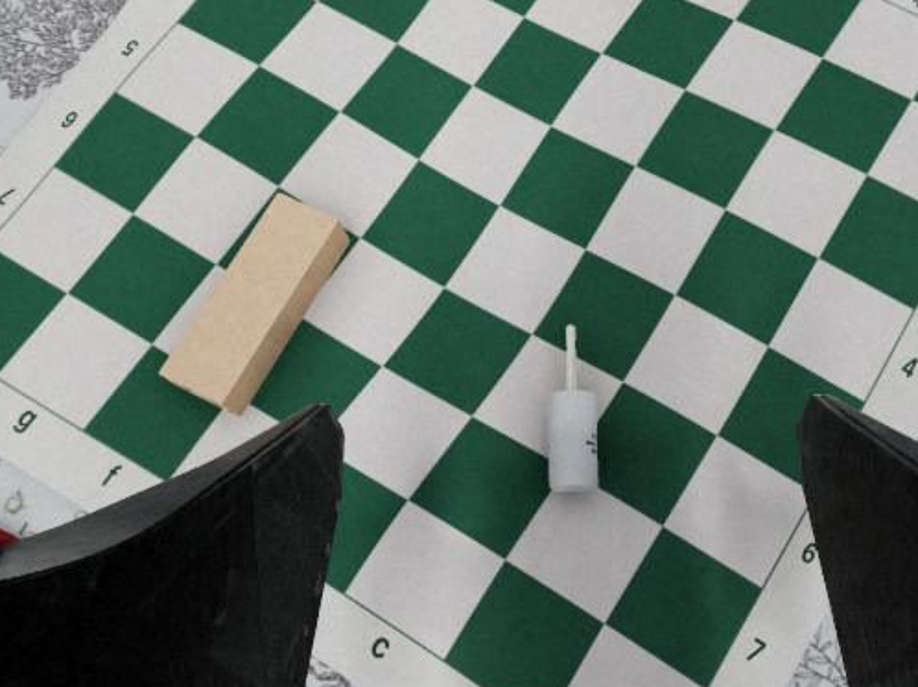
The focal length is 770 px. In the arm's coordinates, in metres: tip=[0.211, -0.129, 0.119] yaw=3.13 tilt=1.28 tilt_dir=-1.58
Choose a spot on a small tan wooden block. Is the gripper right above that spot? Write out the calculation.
Small tan wooden block: pixel (262, 319)
Going straight down, the gripper lands at: (571, 501)
Error right in the image ~ -0.103 m
Error up in the image ~ 0.060 m
Image right, in the arm's axes = (cos(yaw), sin(yaw)) = (cos(3.13), sin(3.13)) = (-1.000, 0.012)
Image up, in the arm's axes = (-sin(yaw), cos(yaw)) = (-0.012, -1.000)
Move = error right * image right + error up * image up = -0.103 * (-1.000, 0.012) + 0.060 * (-0.012, -1.000) = (0.102, -0.061) m
Target = tip + move = (0.211, -0.129) + (0.102, -0.061) = (0.313, -0.190) m
Distance to move = sqrt(0.102**2 + (-0.061)**2) = 0.119 m
Lined up (within 0.02 m)? 0.119 >= 0.02, so no
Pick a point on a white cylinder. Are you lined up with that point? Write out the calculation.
White cylinder: pixel (574, 431)
Going straight down, the gripper lands at: (571, 501)
Error right in the image ~ 0.001 m
Error up in the image ~ 0.019 m
Image right, in the arm's axes = (cos(yaw), sin(yaw)) = (cos(3.13), sin(3.13)) = (-1.000, 0.012)
Image up, in the arm's axes = (-sin(yaw), cos(yaw)) = (-0.012, -1.000)
Move = error right * image right + error up * image up = 0.001 * (-1.000, 0.012) + 0.019 * (-0.012, -1.000) = (-0.001, -0.019) m
Target = tip + move = (0.211, -0.129) + (-0.001, -0.019) = (0.210, -0.148) m
Distance to move = sqrt((-0.001)**2 + (-0.019)**2) = 0.019 m
Lined up (within 0.02 m)? 0.019 < 0.02, so yes
